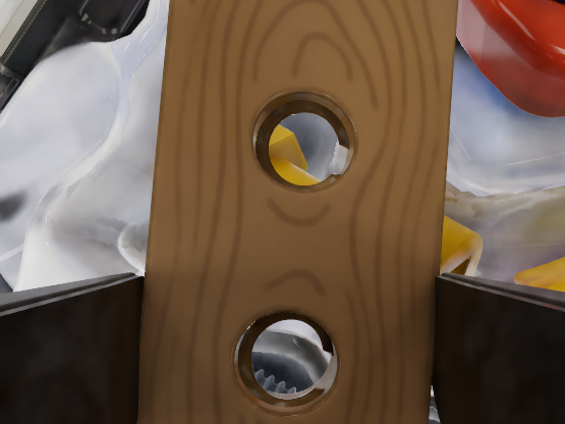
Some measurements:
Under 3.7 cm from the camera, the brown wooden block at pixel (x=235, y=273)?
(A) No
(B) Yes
(A)

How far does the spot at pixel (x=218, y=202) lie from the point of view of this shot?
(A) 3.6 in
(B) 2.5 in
(A)

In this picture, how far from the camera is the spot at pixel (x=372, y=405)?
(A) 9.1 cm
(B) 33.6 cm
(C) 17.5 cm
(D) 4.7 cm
(A)

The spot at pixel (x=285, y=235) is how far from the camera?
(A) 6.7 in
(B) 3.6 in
(B)

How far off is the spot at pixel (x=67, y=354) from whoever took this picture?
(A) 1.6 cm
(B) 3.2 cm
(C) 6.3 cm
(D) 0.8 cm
(C)

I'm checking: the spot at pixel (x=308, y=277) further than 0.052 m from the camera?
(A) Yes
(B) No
(A)

